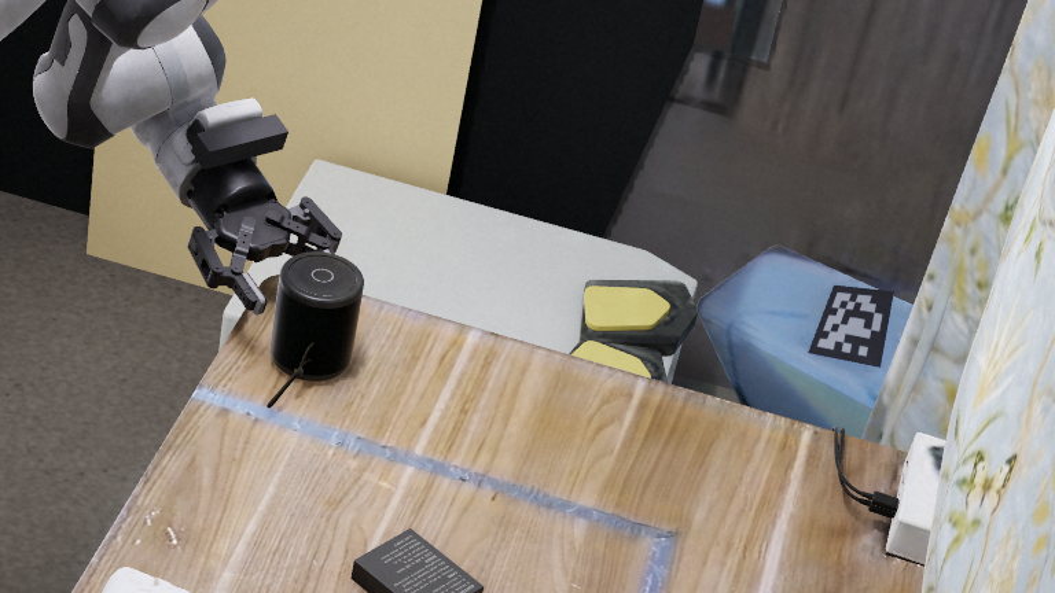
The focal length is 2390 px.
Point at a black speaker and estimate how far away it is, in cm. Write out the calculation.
Location: (319, 323)
Edge pixels: (307, 381), (325, 252)
Apparent size = √((325 - 307)² + (381 - 252)²) = 130 px
Real size ≈ 12.4 cm
Depth = focal length · real size / apparent size = 2390 · 12.4 / 130 = 228.0 cm
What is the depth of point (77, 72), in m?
2.183
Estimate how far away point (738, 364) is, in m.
3.403
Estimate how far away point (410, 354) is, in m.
2.340
